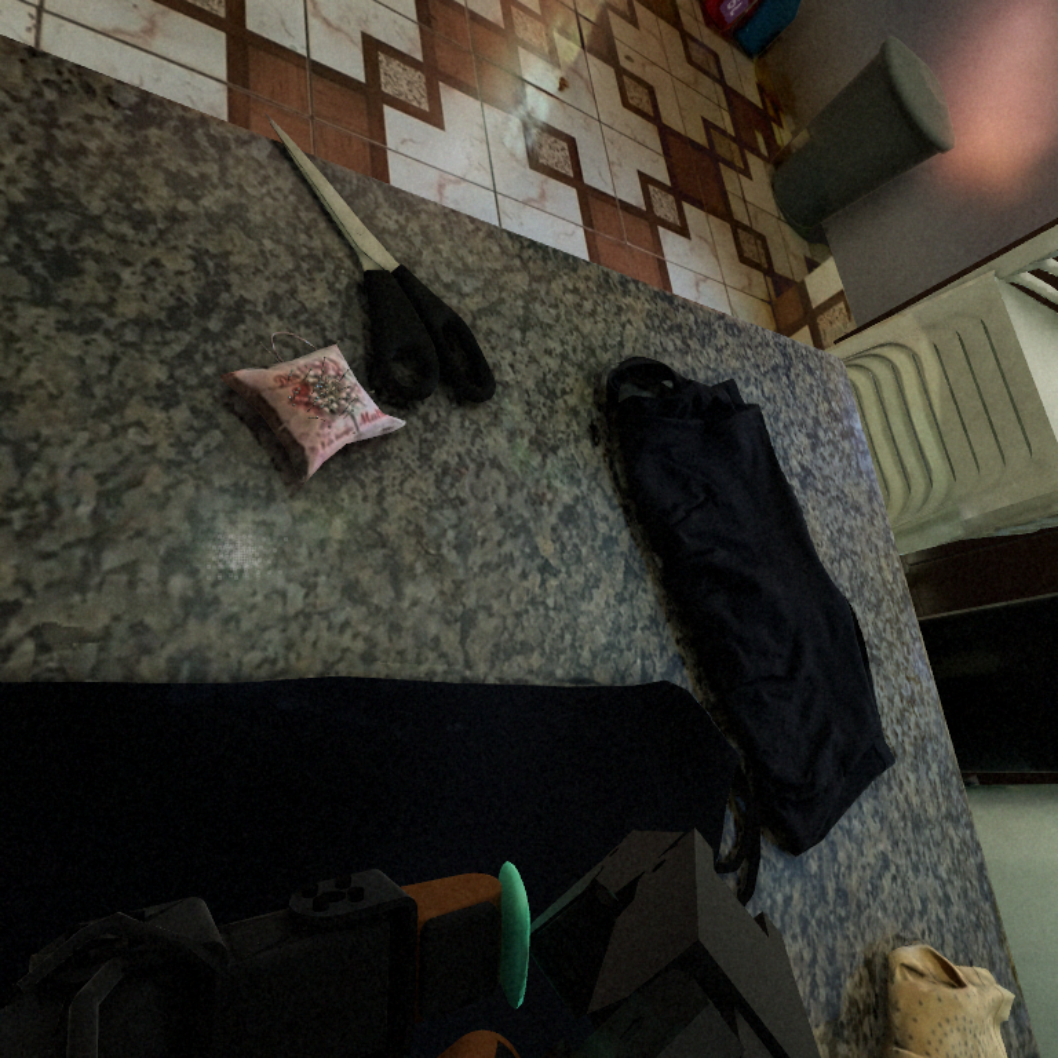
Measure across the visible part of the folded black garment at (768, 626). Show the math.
True span: about 39.5 cm
Edge pixels: (658, 361), (846, 811)
Apparent span = sqrt((846 - 658)^2 + (811 - 361)^2) = 488 px
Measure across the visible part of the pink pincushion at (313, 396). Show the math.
True span: about 5.3 cm
Edge pixels: (271, 429), (350, 369)
Apparent span = sqrt((350 - 271)^2 + (429 - 369)^2) = 99 px
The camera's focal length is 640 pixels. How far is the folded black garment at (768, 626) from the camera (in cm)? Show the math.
Depth = focal length * true span / apparent span = 640 * 39.5 / 488 = 51.8 cm
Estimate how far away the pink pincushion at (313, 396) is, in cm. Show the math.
Depth = focal length * true span / apparent span = 640 * 5.3 / 99 = 34.3 cm
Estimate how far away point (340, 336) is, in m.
0.384
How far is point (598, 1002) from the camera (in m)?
0.091
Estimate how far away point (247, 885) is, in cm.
27.3
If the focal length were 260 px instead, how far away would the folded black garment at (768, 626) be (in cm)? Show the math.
Depth = focal length * true span / apparent span = 260 * 39.5 / 488 = 21.0 cm
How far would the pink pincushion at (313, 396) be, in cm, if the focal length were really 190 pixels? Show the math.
Depth = focal length * true span / apparent span = 190 * 5.3 / 99 = 10.2 cm
